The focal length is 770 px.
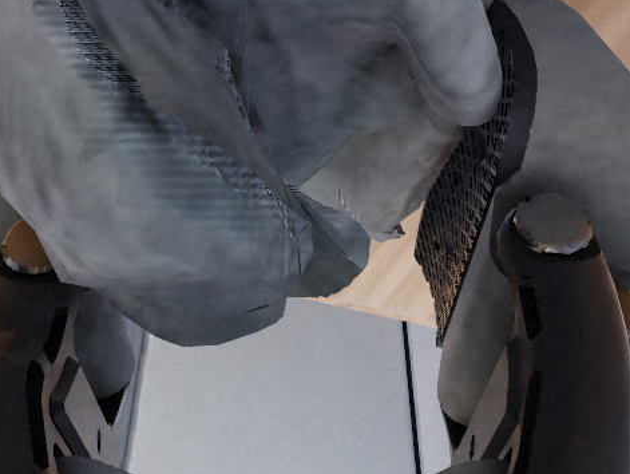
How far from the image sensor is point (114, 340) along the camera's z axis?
98mm

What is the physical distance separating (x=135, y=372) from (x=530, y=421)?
328mm

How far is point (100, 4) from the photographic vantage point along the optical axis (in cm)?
6.5

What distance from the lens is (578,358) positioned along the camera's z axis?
7.0cm

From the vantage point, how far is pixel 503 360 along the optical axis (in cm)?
7.9

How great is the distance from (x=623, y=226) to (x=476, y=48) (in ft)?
0.09

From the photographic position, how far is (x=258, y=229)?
6.3 cm

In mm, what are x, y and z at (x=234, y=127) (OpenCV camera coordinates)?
(-7, -10, 69)

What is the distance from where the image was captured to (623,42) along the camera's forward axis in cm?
17.1

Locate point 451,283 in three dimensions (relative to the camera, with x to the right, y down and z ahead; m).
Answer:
(0.021, 0.007, 0.121)

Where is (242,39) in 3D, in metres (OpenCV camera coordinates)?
(-0.008, -0.023, 0.086)

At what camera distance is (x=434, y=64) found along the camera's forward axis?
3.22 inches

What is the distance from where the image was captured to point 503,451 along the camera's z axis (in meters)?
0.08

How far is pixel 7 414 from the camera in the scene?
65 mm
